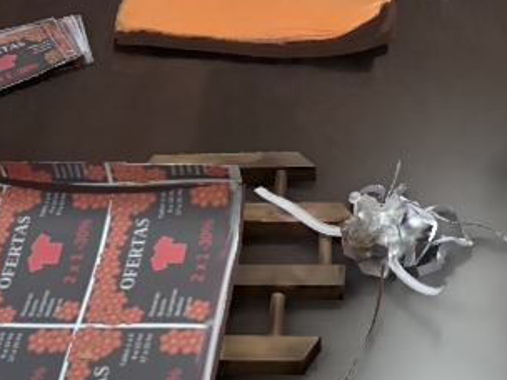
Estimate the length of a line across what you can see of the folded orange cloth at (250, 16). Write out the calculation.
Actual size: about 23.3 cm
Endpoints: (116, 18), (396, 15)
Size in the image = sqrt((396 - 116)^2 + (18 - 15)^2) = 280 px
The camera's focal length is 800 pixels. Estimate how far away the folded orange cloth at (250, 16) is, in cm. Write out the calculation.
Depth = focal length * actual size / size in the image = 800 * 23.3 / 280 = 66.6 cm
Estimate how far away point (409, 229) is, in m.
0.454
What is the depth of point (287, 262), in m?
0.478
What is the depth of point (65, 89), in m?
0.638
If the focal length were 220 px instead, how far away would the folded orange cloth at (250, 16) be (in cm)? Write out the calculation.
Depth = focal length * actual size / size in the image = 220 * 23.3 / 280 = 18.3 cm
